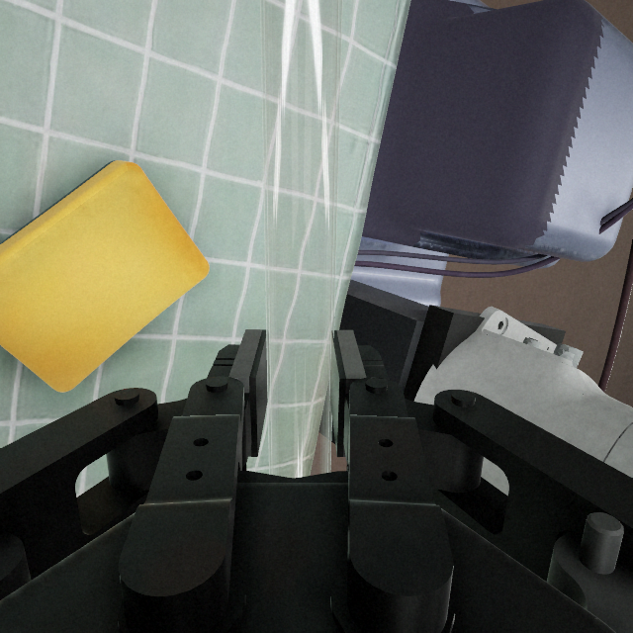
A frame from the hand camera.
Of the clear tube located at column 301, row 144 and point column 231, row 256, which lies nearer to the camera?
the clear tube located at column 301, row 144
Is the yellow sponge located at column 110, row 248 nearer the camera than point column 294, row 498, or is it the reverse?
point column 294, row 498
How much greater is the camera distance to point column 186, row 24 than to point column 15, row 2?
42 mm
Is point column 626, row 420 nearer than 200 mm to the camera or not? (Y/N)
N
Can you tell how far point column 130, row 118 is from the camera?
250 mm
